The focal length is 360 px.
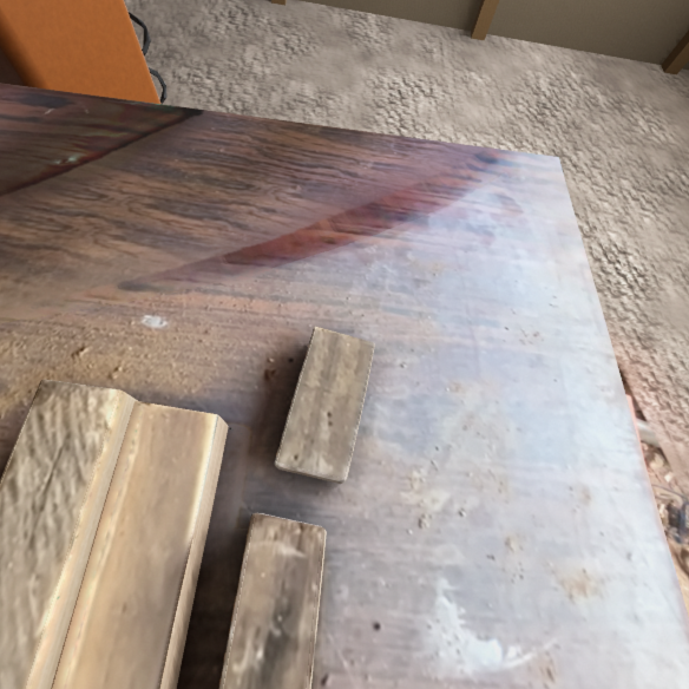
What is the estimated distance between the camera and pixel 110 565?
0.276 ft

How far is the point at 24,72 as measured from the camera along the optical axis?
1.105 ft

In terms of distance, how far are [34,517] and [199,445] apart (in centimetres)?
3.8

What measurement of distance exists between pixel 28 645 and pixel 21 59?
1.542ft

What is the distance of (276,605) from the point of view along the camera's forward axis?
0.271 feet

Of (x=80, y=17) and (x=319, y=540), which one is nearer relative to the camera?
(x=319, y=540)

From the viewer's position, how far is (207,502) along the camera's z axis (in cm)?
9.7

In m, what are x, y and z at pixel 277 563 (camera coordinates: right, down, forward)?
(-0.017, 0.054, 0.086)

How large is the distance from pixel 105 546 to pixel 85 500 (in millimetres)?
13

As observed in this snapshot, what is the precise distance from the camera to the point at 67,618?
0.257 feet

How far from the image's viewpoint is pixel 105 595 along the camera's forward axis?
3.22 inches

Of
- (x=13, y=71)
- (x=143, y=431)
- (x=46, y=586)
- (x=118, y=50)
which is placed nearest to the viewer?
(x=46, y=586)

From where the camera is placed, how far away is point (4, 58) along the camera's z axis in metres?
0.329

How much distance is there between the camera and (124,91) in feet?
1.379

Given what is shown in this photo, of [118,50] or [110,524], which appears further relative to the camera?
[118,50]

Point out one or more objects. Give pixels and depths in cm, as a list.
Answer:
- long wooden bar (267, 682): 7.6 cm
- wooden block (338, 375): 11.3 cm

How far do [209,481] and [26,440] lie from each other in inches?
1.78

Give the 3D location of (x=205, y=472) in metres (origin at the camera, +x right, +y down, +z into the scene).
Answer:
(-0.038, 0.035, 0.095)
